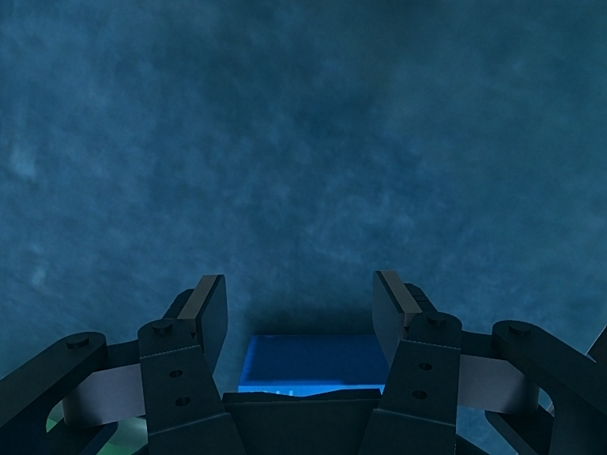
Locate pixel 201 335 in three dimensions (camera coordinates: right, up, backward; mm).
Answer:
(-28, -29, -119)

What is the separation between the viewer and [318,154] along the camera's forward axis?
0.229 m

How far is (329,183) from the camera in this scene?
0.234m

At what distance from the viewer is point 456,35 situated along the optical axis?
0.209 m

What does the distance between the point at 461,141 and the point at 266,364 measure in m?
0.157

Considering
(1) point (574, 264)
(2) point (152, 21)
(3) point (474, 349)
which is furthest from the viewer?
(1) point (574, 264)

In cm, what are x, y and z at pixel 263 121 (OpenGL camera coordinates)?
(-2.0, 5.4, -22.2)

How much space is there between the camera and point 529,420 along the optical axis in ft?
0.339

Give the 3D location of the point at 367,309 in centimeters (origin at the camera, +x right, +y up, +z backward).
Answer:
(3.8, -4.9, -26.2)

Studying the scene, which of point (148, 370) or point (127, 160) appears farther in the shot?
point (127, 160)

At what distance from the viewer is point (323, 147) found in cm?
22.7

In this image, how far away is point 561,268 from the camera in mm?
254

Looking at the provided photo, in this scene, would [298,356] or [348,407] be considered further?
[298,356]

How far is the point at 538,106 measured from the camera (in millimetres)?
221

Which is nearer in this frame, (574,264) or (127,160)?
(127,160)

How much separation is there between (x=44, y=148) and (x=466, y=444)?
235 millimetres

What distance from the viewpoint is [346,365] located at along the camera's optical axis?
23.8cm

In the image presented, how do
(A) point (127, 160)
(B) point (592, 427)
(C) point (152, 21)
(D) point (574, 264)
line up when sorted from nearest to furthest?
(B) point (592, 427)
(C) point (152, 21)
(A) point (127, 160)
(D) point (574, 264)

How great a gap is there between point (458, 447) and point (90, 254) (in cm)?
23.0

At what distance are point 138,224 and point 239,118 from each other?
81 millimetres

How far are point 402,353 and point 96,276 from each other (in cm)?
21.6

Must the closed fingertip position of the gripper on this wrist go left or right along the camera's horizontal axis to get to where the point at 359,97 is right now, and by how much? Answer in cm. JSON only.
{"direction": "right", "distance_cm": 2.9}

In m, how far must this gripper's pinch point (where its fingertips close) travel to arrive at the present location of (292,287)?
0.104

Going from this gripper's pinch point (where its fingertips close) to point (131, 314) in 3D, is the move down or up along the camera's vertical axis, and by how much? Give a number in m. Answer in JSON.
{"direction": "down", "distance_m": 0.026}

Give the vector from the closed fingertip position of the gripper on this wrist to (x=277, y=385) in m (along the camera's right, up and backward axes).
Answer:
(-0.012, -0.053, -0.069)

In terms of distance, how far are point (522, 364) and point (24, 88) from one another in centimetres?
24.1

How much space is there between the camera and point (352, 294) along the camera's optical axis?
0.849ft
